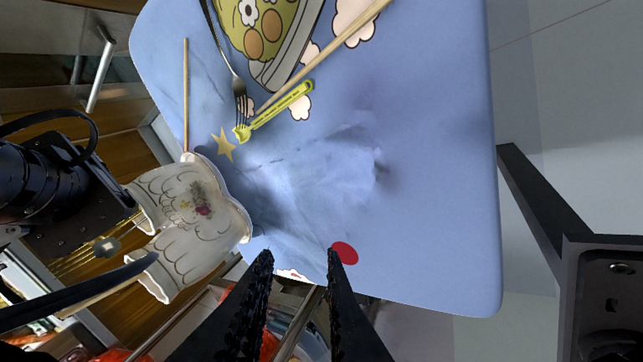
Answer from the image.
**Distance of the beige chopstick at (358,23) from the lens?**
0.16 m

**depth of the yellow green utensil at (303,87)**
0.20 m

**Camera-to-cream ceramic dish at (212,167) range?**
0.33 m

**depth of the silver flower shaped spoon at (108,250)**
0.29 m

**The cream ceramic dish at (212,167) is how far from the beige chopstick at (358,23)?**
0.29 m

